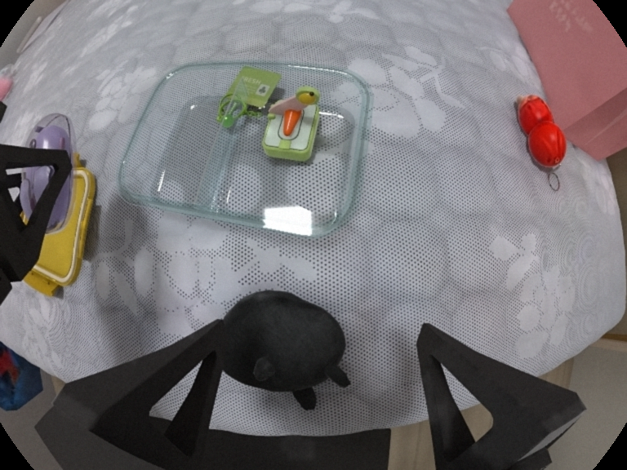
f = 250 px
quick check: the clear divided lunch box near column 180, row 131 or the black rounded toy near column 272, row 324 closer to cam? The black rounded toy
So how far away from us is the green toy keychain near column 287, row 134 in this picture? Approx. 18.2 centimetres
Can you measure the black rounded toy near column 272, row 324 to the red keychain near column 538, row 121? Approx. 34.3 centimetres
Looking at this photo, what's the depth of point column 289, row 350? Approx. 13.7 centimetres
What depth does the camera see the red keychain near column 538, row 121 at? Approx. 18.7 centimetres
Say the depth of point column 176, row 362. Approx. 6.4 centimetres
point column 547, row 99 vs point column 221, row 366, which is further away Point column 547, row 99
